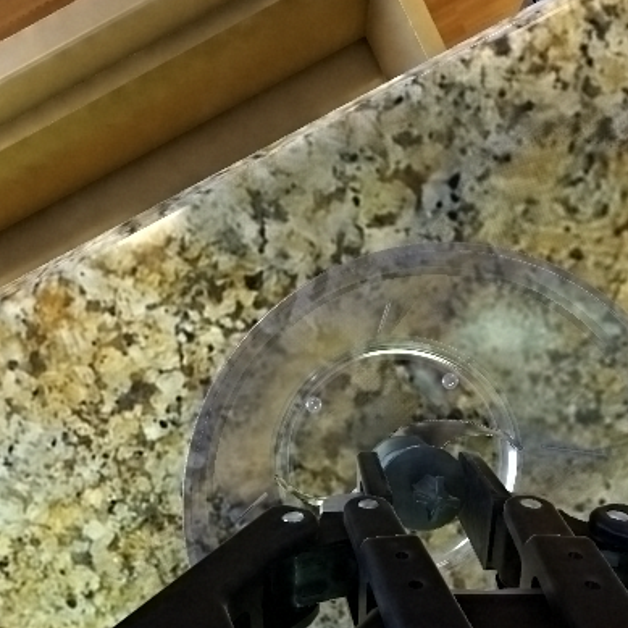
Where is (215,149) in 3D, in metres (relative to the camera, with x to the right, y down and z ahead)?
(-0.068, -0.106, 0.397)

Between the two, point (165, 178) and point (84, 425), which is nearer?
point (84, 425)

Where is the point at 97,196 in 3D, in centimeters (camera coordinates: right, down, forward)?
(-15.1, -7.5, 39.3)

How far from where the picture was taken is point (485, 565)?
125mm

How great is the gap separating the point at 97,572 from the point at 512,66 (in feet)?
0.967

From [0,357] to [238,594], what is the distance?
0.655ft

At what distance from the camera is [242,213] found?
0.246 metres

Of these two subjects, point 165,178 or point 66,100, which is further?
point 165,178

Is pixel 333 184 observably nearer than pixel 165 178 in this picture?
Yes

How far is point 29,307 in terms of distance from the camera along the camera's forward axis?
241mm

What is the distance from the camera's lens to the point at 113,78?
0.331 meters

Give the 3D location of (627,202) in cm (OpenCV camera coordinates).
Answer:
(14.1, -4.6, 24.3)

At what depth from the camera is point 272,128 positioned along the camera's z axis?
0.398 metres

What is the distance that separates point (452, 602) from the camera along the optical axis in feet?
0.237

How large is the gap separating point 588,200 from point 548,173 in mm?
22

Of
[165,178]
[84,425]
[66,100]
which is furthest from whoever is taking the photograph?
[165,178]

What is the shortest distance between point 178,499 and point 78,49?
0.241 m

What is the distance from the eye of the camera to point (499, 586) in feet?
0.378

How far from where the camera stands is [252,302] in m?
0.239

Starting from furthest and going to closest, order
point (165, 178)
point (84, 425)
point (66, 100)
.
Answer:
point (165, 178)
point (66, 100)
point (84, 425)

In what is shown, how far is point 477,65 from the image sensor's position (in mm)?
255

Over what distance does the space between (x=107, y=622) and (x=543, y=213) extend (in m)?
0.274

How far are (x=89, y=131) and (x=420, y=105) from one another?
0.208 meters
